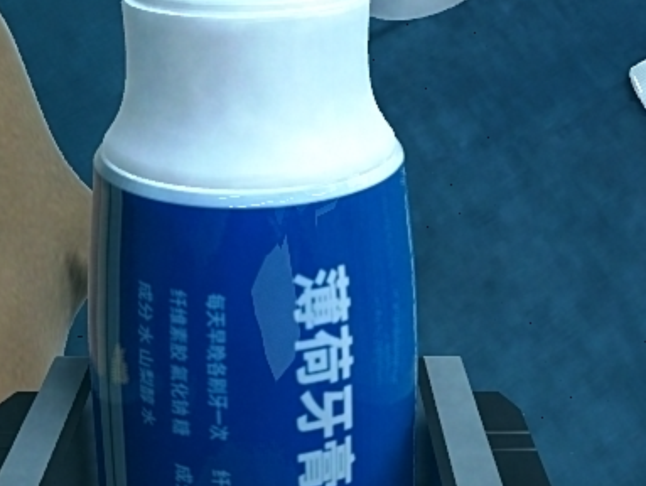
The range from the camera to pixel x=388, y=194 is thirteen centimetres.
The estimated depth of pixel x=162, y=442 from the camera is thirteen centimetres.
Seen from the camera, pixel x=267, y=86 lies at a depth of twelve centimetres.
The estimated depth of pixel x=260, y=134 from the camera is twelve centimetres.
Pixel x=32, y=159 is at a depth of twenty-eight centimetres.
